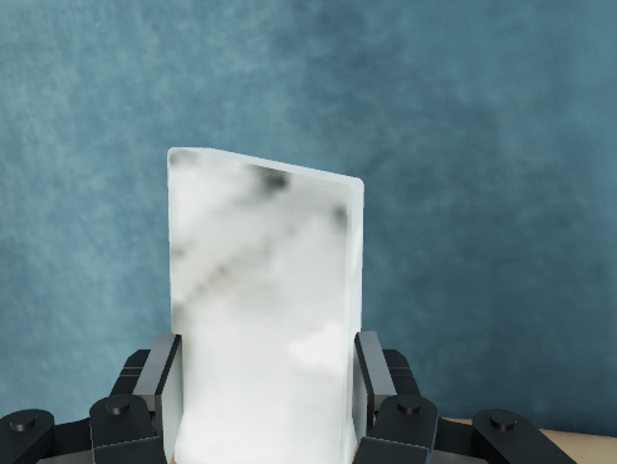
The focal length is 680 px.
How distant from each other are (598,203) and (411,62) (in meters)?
0.106

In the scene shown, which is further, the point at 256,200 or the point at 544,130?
the point at 544,130

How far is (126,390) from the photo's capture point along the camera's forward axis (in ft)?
0.527

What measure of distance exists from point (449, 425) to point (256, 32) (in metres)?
0.242

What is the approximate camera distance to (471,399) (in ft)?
1.145

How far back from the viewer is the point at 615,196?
0.309 m

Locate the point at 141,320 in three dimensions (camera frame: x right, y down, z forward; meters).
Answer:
(-0.098, 0.051, 0.394)

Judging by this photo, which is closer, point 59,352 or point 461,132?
point 461,132

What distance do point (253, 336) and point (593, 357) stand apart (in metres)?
0.215

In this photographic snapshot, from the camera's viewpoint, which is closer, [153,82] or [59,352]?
[153,82]

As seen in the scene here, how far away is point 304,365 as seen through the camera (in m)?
0.173

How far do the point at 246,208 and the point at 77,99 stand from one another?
9.58 inches

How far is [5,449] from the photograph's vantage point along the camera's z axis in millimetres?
129

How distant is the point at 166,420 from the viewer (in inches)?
6.22

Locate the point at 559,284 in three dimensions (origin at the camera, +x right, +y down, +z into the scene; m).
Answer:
(0.118, 0.025, 0.324)

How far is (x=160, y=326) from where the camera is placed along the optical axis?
15.41 inches

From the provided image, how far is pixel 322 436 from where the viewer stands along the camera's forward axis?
0.576ft
